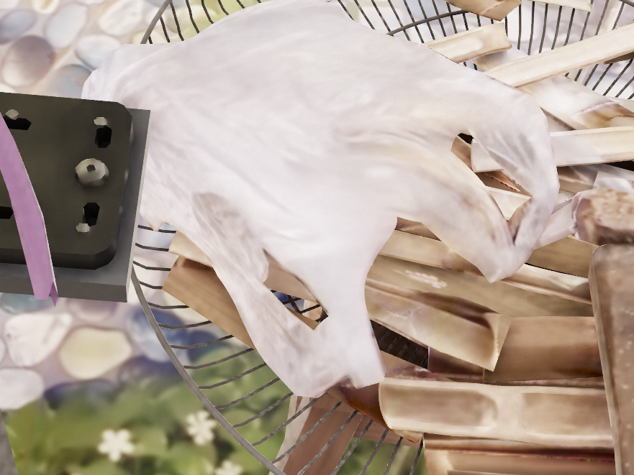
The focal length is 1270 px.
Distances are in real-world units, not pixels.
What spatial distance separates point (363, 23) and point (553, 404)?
0.60 meters

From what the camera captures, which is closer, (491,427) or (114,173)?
(114,173)

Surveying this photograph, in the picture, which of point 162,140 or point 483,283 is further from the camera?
point 483,283

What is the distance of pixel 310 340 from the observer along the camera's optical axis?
573mm

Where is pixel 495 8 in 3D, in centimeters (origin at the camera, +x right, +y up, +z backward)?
(10.6, 13.6, -76.1)

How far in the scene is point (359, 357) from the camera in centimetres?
58.1

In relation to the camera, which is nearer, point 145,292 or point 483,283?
point 483,283

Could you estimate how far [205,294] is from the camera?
0.64 meters

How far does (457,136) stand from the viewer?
0.72 metres

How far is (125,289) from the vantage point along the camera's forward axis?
0.45 meters

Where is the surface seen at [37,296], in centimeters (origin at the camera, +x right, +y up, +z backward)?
(-7.7, -1.6, -34.5)

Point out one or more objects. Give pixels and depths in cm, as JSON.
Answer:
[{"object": "curved beige strip", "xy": [406, 308], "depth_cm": 63.4}, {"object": "long wood split", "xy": [565, 417], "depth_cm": 62.2}, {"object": "light tan strip", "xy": [459, 50], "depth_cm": 75.3}, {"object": "translucent plastic bag", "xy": [250, 128], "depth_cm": 55.3}]

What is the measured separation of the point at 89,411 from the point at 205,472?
97 millimetres

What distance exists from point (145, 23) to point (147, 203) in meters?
0.55

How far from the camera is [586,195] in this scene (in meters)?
0.66

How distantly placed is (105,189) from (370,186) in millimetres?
186

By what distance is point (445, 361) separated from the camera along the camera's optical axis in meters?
0.64

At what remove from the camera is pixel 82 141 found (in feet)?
1.53
